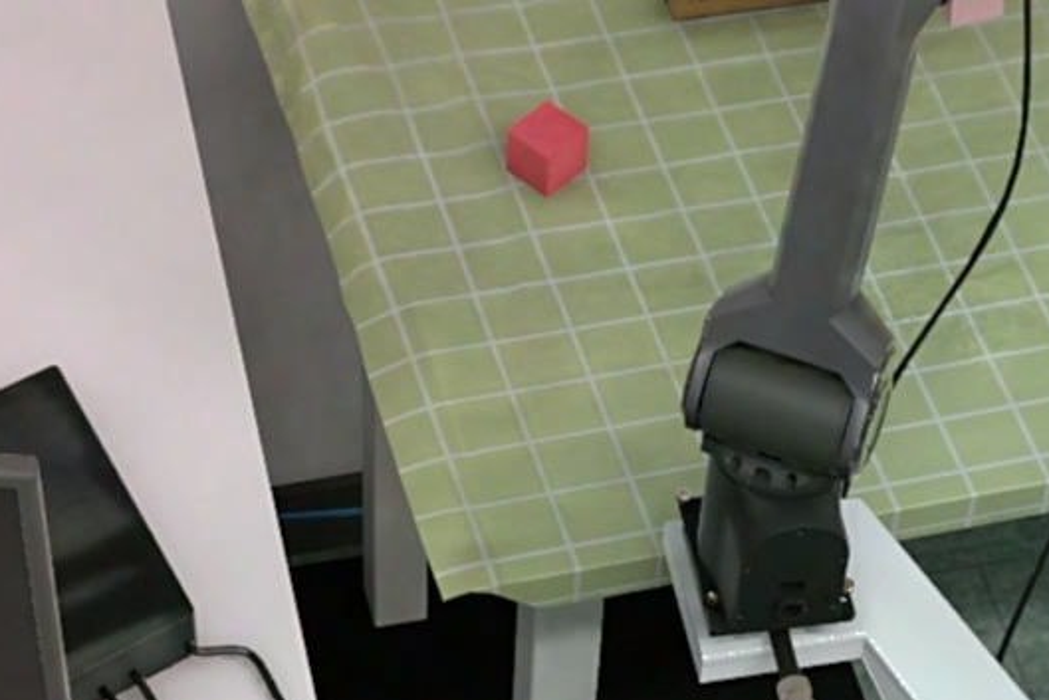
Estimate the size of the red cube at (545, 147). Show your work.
Real span ≈ 5.3 cm
Edges: (512, 124), (581, 172)
Span in pixels = √((581 - 512)² + (172 - 124)²) = 84 px
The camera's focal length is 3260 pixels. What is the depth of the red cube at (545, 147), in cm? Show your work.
Distance = focal length × real span / span in pixels = 3260 × 5.3 / 84 = 205.7 cm
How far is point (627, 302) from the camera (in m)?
1.95
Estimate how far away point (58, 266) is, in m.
1.88
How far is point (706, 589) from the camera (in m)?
1.74
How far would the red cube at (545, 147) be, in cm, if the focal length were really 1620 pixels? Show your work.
Distance = focal length × real span / span in pixels = 1620 × 5.3 / 84 = 102.2 cm
